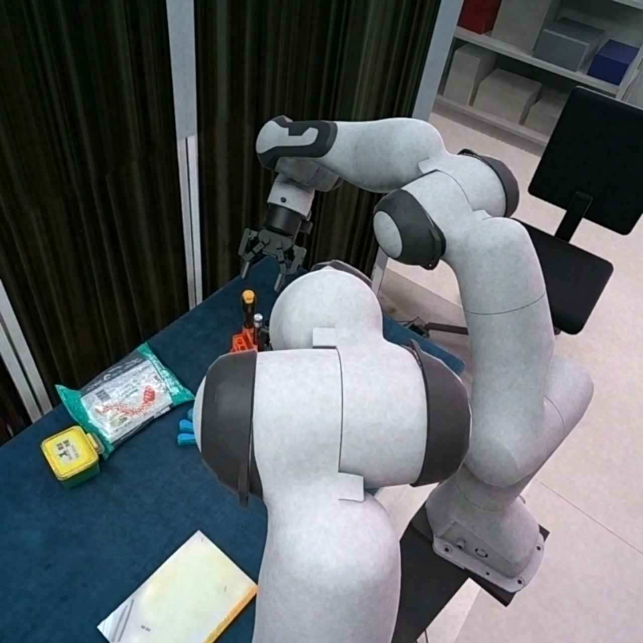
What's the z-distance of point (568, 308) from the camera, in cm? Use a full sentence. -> Along the camera's viewing axis, point (568, 308) is 189.7 cm out.
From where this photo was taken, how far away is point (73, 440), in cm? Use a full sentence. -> Relative to the camera, point (73, 440) sits at a depth of 104.4 cm.
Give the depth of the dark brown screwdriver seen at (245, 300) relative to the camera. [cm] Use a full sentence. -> Seen from the camera, the dark brown screwdriver seen at (245, 300) lies at a depth of 116.2 cm.
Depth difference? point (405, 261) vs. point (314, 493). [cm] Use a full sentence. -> The depth of point (405, 261) exceeds that of point (314, 493) by 37.0 cm.
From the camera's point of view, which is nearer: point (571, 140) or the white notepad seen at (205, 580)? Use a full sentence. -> Between point (571, 140) and the white notepad seen at (205, 580), the lens is nearest to the white notepad seen at (205, 580).
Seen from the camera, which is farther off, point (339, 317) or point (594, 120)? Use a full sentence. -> Of point (339, 317) and point (594, 120), the camera is farther from point (594, 120).
